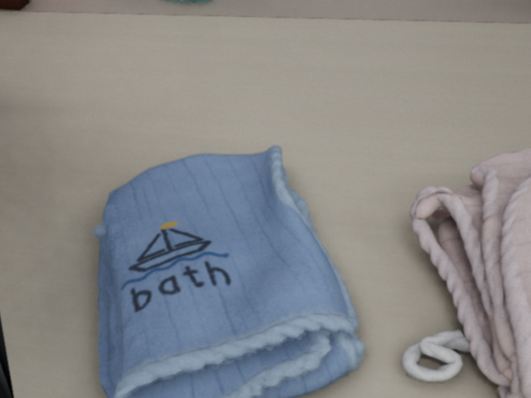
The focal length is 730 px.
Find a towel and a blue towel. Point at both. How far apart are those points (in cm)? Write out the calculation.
Towel: pixel (477, 256), depth ≈ 34.4 cm
Blue towel: pixel (192, 283), depth ≈ 35.2 cm
Gap across the image ≈ 13.4 cm
Depth gap = 35.2 − 34.4 = 0.8 cm
Straight-line distance = √(gap across the image² + depth gap²) = √(13.4² + 0.8²) = 13.4 cm
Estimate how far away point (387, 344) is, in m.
0.358
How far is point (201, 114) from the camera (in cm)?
54.1
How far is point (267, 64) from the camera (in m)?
0.594
